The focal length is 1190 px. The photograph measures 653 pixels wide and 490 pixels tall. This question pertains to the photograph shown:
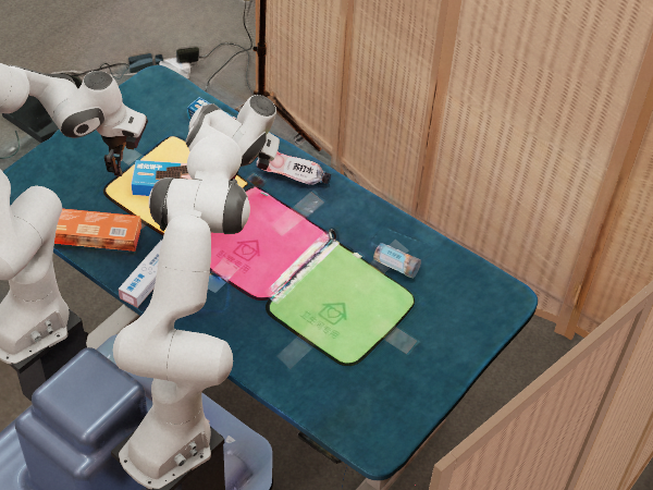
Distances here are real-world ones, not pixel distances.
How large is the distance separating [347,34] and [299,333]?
1.260 m

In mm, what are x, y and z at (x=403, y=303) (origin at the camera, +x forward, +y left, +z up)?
(3089, -198, -150)

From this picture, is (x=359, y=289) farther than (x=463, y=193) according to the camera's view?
No

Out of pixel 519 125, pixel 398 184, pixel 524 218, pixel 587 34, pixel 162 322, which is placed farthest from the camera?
pixel 398 184

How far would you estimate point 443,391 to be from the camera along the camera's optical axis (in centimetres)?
292.7

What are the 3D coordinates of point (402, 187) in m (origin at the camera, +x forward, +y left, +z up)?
(3.903, -0.247, 0.187)

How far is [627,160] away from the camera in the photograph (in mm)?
3303

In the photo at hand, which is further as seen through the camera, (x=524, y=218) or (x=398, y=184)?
(x=398, y=184)

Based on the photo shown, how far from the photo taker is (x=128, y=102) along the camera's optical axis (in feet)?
11.532

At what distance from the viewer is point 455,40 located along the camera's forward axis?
3.283 metres

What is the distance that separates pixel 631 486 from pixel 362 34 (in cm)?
160.0

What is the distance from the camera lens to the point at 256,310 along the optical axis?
3.055 m

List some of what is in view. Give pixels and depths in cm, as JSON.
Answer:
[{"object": "clear drink bottle", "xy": [312, 169], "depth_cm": 329.6}, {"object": "green mat", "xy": [327, 297], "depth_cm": 308.8}, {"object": "orange box", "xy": [69, 225], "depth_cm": 315.0}]

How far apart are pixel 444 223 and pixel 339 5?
779 millimetres

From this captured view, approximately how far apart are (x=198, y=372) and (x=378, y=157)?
1665mm

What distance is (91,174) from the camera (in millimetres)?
3327

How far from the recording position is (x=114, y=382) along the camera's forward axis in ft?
9.396

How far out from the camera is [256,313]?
305.1 cm
